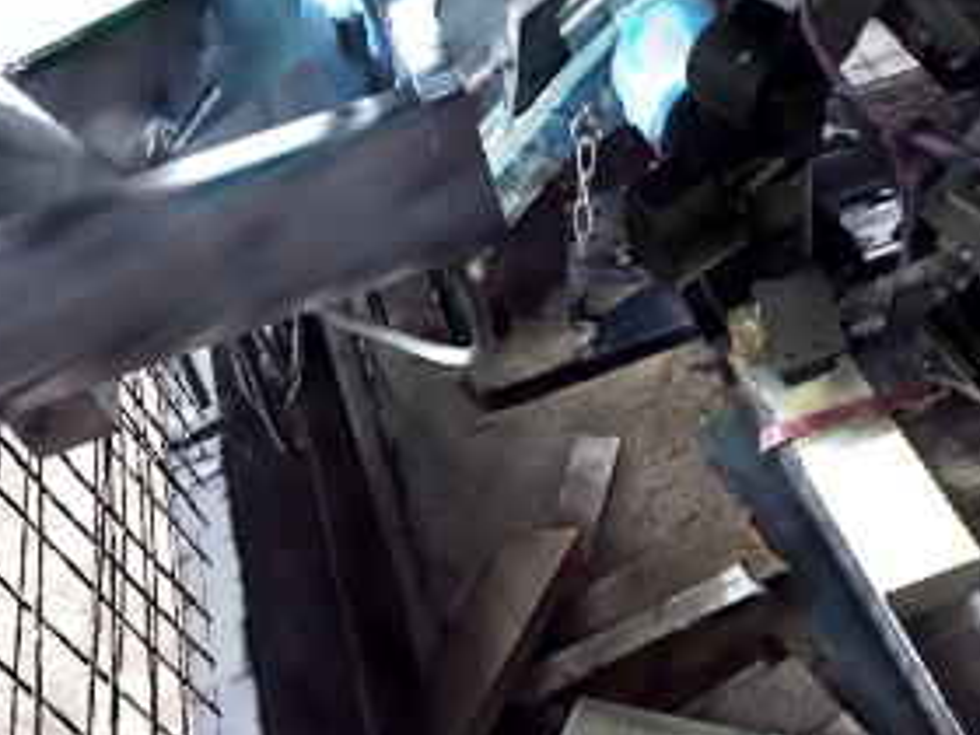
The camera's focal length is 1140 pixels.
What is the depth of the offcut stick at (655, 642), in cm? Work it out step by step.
Real span ≈ 18.1 cm
Edge pixels: (497, 718), (765, 590)
Apparent span = √((765 − 497)² + (718 − 590)²) = 297 px
Depth = focal length × real span ÷ apparent span = 1140 × 18.1 ÷ 297 = 69.5 cm
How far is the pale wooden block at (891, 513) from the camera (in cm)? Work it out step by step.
Real span ≈ 7.2 cm
Edge pixels: (847, 539), (937, 486)
Apparent span = √((937 − 847)² + (539 − 486)²) = 104 px
Depth = focal length × real span ÷ apparent span = 1140 × 7.2 ÷ 104 = 78.9 cm
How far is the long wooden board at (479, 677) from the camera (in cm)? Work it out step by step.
Real span ≈ 5.5 cm
Edge pixels: (434, 653), (510, 694)
Apparent span = √((510 − 434)² + (694 − 653)²) = 86 px
Depth = focal length × real span ÷ apparent span = 1140 × 5.5 ÷ 86 = 72.9 cm
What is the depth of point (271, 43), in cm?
33.2
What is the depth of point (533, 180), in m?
0.908
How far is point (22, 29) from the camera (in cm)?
24.8
